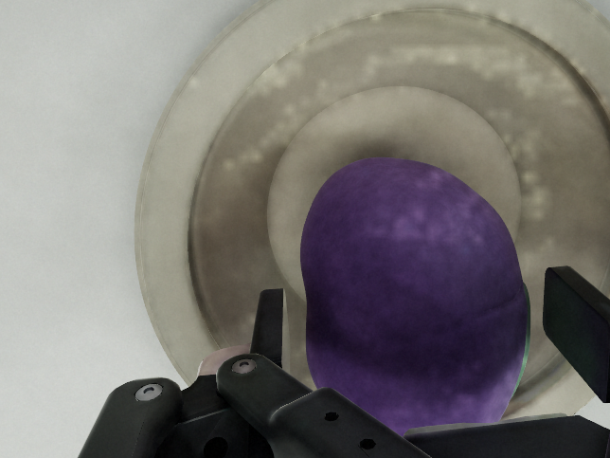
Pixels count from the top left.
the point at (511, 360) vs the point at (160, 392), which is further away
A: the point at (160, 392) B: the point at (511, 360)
B: the point at (511, 360)
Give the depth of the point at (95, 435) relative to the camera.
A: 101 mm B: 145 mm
A: 101 mm
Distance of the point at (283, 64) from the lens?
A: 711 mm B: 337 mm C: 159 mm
C: 159 mm
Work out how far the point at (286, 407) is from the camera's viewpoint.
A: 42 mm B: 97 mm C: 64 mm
B: 97 mm
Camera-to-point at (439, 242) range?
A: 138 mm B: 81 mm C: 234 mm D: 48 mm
A: 138 mm
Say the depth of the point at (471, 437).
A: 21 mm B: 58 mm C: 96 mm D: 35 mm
C: 96 mm
